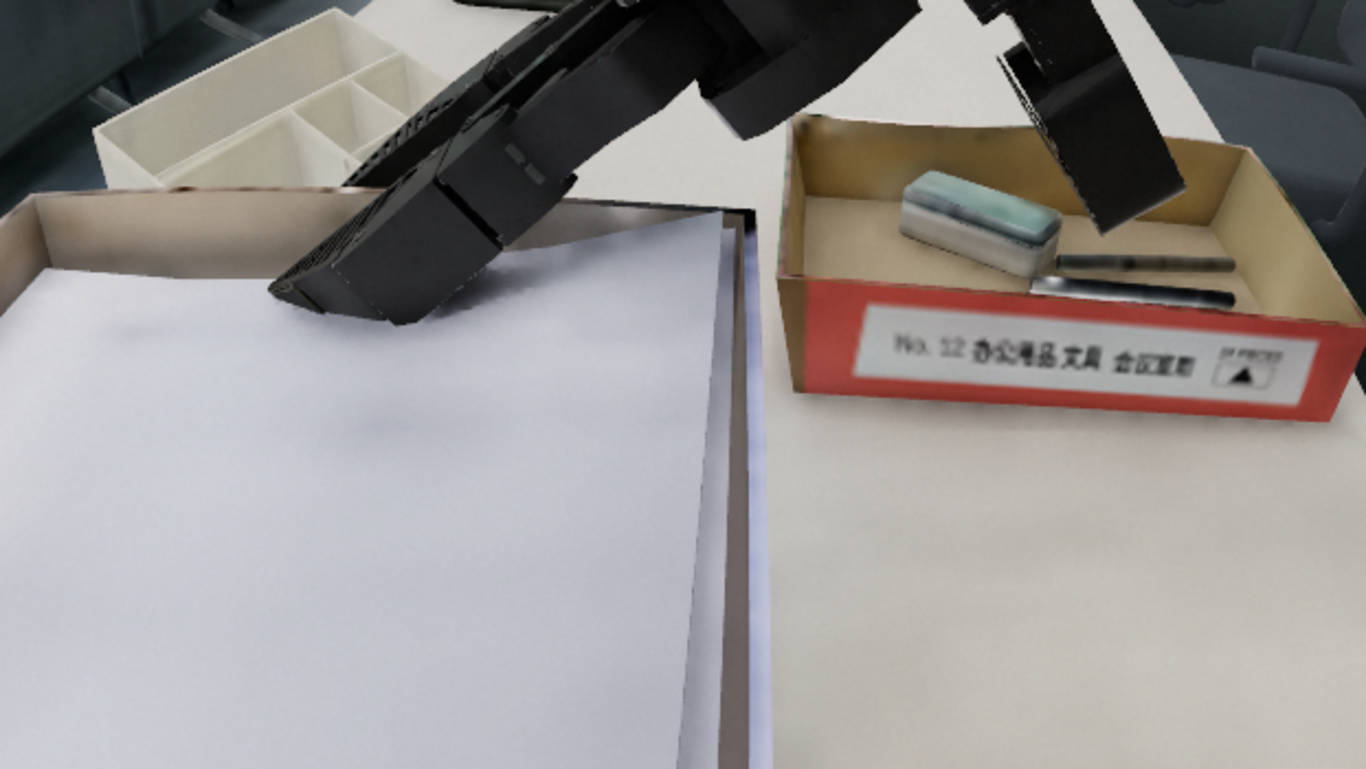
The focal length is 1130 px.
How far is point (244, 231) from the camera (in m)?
0.321
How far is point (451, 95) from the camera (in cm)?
32.1
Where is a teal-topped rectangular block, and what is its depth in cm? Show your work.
Pixel: (1028, 236)
Edge pixels: (902, 198), (1056, 250)
Size in pixels = √((1056 − 902)² + (250 − 198)²) = 163 px
Real size ≈ 10.5 cm
Depth = focal length × real size / size in pixels = 1130 × 10.5 / 163 = 72.8 cm
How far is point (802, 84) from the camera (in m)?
0.239
